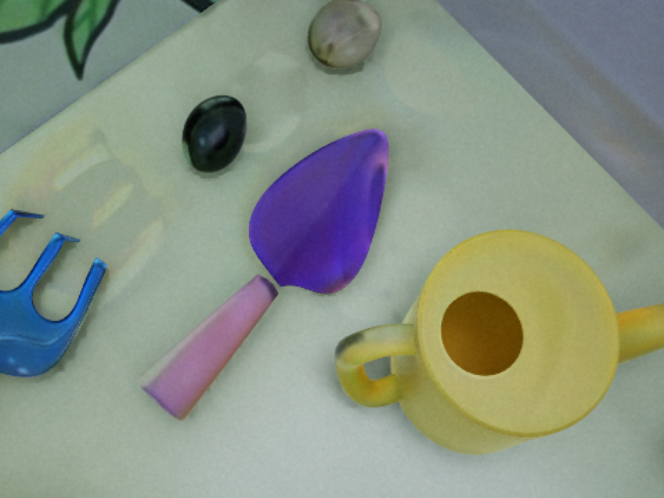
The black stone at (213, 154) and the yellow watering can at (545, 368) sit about 23.8 centimeters from each other.
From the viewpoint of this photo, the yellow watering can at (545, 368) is 37.0 centimeters away.
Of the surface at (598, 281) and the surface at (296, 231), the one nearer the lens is the surface at (598, 281).
